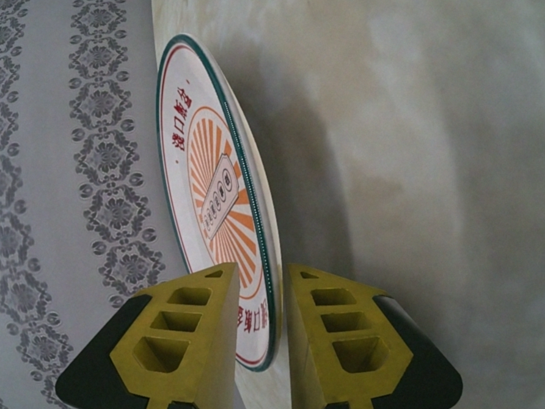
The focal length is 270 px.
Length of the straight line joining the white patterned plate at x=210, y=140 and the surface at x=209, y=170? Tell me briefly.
Straight line: 22 millimeters.

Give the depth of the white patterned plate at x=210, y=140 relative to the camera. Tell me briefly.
It's roughly 149 millimeters from the lens.

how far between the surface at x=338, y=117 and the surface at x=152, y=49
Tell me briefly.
Close to 282 millimeters.

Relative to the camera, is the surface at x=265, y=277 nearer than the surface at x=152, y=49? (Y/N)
Y

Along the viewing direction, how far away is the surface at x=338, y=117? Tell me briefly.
It's about 91 millimeters away.

